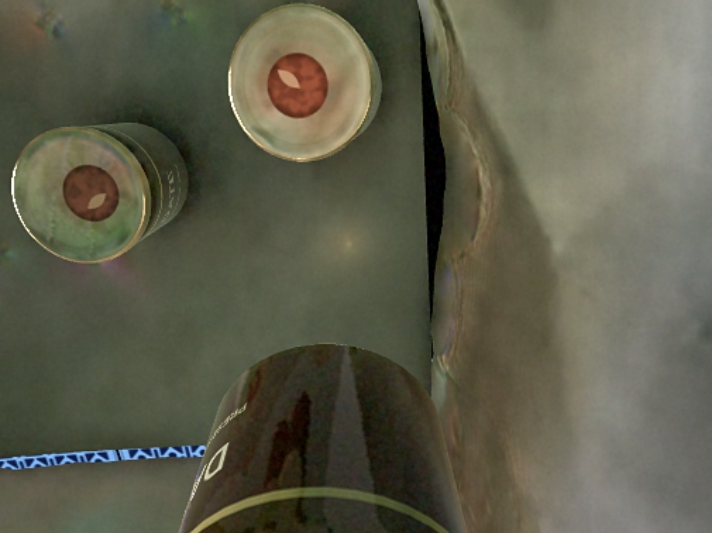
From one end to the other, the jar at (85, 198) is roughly 0.070 m.
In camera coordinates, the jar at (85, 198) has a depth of 0.211 m.
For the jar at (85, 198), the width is 0.048 m.
